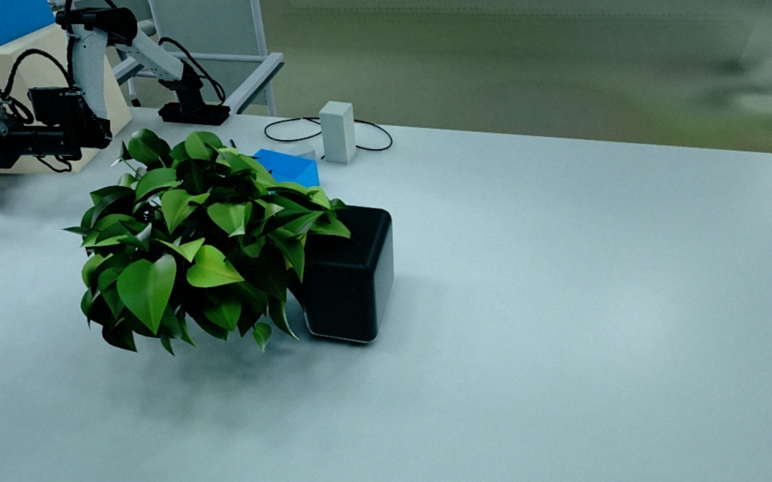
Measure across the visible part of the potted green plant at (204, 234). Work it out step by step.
Physical size ≈ 26.4 cm
Endpoints: (153, 337), (245, 155)
Apparent size = √((245 − 153)² + (337 − 155)²) = 204 px
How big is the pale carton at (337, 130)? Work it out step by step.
Physical size ≈ 14.6 cm
Endpoints: (335, 101), (340, 163)
Apparent size = √((340 − 335)² + (163 − 101)²) = 62 px
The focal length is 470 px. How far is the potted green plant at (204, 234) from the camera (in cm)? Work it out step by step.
Distance = focal length × physical size ÷ apparent size = 470 × 26.4 ÷ 204 = 60.8 cm
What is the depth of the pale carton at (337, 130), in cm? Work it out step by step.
Distance = focal length × physical size ÷ apparent size = 470 × 14.6 ÷ 62 = 110.7 cm
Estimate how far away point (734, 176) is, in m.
1.076
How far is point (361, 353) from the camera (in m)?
0.751
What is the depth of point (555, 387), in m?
0.694
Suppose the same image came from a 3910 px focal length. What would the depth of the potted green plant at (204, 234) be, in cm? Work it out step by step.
Distance = focal length × physical size ÷ apparent size = 3910 × 26.4 ÷ 204 = 506.0 cm
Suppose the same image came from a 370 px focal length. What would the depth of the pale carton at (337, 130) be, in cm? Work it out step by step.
Distance = focal length × physical size ÷ apparent size = 370 × 14.6 ÷ 62 = 87.1 cm
